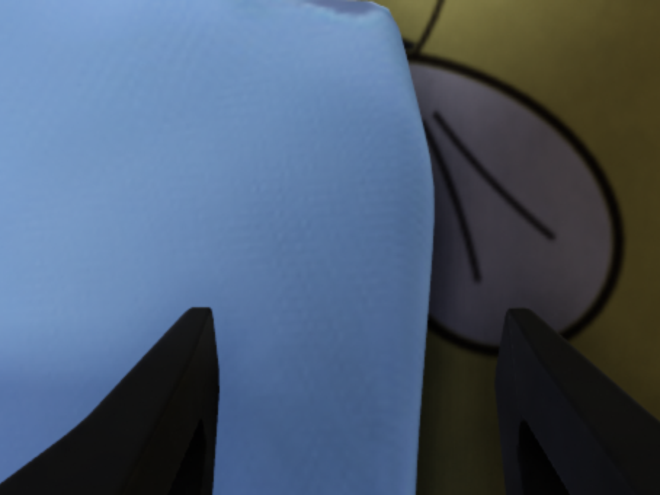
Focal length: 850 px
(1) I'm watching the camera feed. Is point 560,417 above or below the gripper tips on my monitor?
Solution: below
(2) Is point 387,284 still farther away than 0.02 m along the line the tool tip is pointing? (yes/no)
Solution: no
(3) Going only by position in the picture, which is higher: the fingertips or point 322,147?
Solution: point 322,147
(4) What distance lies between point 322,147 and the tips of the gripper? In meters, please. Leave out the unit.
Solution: 0.031
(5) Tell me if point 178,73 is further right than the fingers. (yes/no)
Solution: no
